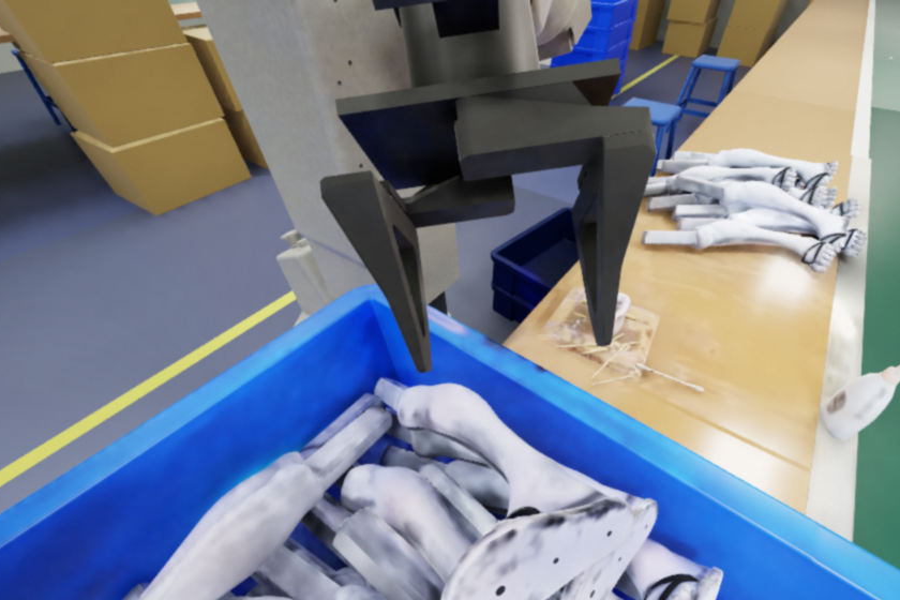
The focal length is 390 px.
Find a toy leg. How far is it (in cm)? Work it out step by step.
Location: (270, 512)
Edge pixels: (207, 529), (247, 577)
Span in pixels = sqrt((247 - 207)^2 + (577 - 529)^2) = 62 px
Actual span: about 3.7 cm
Distance = focal length * actual span / span in pixels = 390 * 3.7 / 62 = 23.3 cm
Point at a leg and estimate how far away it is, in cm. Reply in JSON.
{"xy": [526, 567], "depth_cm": 15.1}
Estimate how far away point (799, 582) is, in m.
0.219
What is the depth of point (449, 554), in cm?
20.9
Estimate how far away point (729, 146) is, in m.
0.963
